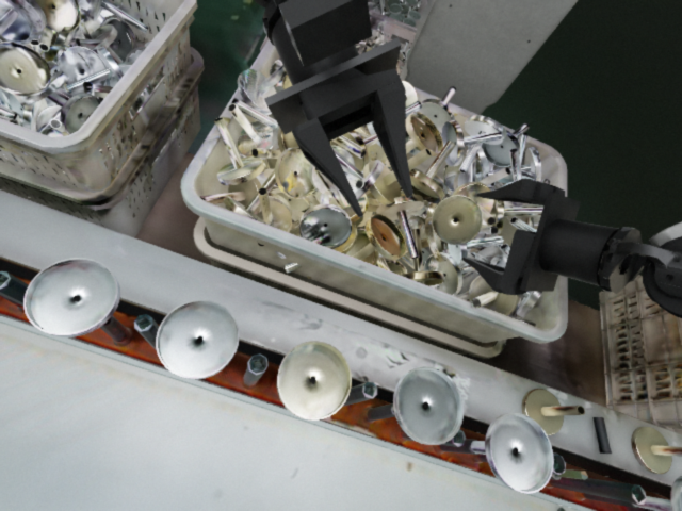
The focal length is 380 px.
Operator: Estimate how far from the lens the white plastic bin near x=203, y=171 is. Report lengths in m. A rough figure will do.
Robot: 0.47
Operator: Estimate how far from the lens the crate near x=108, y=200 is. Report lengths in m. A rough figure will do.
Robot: 0.54
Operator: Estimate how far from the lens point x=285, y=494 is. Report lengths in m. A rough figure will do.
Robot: 0.45
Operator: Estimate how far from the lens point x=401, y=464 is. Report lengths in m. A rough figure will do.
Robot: 0.49
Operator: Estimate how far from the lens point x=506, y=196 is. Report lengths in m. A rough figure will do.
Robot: 0.41
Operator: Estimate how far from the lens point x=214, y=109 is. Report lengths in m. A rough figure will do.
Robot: 1.65
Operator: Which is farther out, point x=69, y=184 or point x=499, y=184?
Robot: point x=499, y=184
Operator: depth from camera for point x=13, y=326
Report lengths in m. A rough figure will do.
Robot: 0.44
